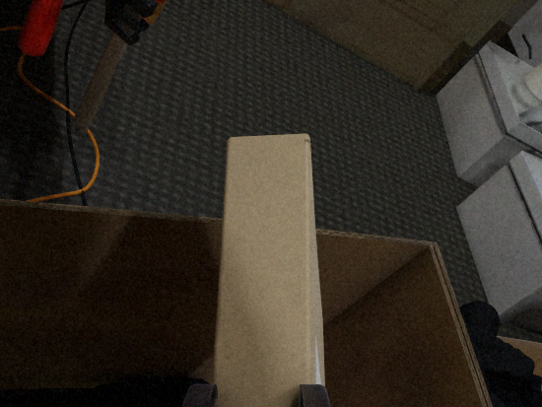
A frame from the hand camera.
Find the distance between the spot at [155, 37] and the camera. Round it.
Roughly 171 centimetres
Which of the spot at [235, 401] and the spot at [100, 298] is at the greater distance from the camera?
The spot at [100, 298]
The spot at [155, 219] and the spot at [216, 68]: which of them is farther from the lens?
The spot at [216, 68]
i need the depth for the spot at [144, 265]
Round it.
Roughly 36 centimetres
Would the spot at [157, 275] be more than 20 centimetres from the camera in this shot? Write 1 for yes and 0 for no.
1
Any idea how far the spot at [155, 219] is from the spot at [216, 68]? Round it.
Roughly 150 centimetres
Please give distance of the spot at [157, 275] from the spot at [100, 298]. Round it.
Roughly 4 centimetres
